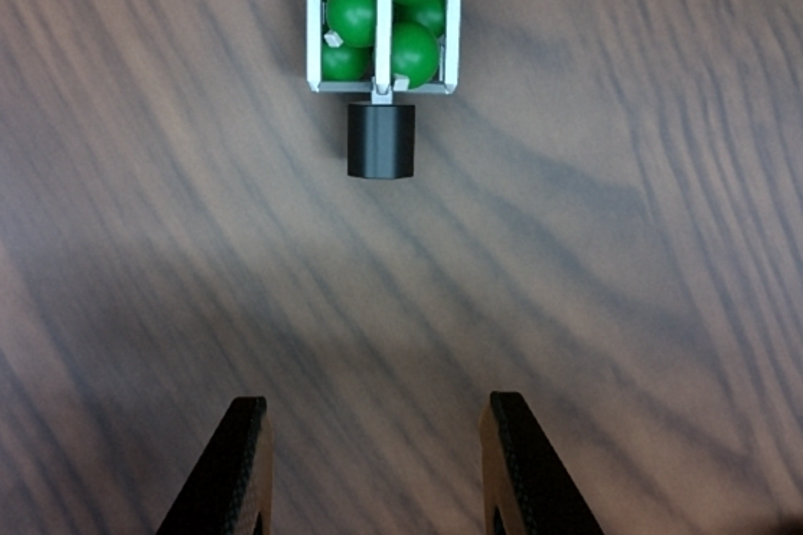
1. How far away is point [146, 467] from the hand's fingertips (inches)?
Roughly 3.3 inches
